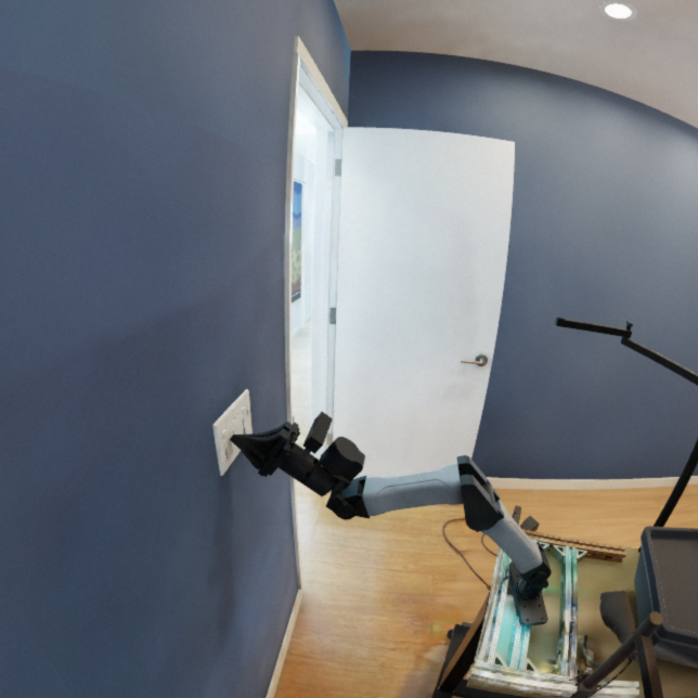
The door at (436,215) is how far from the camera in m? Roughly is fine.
1.6

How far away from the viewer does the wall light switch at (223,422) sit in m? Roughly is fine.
0.7

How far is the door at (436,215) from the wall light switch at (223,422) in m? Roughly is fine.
1.4

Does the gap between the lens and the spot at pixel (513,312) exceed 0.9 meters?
yes

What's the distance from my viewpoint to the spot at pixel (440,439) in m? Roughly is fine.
2.0

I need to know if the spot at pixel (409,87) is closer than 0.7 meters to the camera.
no

